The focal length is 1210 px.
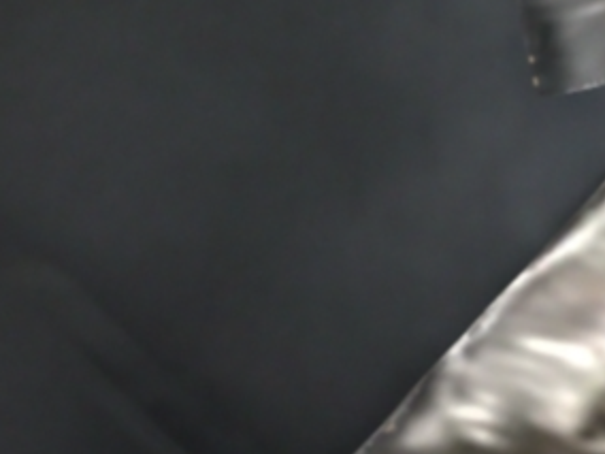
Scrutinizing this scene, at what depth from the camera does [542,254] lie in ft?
0.582

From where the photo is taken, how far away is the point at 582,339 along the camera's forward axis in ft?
0.541

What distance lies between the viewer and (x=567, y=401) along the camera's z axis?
0.163m

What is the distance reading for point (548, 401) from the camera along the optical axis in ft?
0.535

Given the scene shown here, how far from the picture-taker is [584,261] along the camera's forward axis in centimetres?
17.4

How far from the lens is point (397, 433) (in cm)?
17.3

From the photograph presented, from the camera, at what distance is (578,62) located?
0.189 metres

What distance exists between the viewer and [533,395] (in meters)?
0.164

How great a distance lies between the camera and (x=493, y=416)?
16.6cm
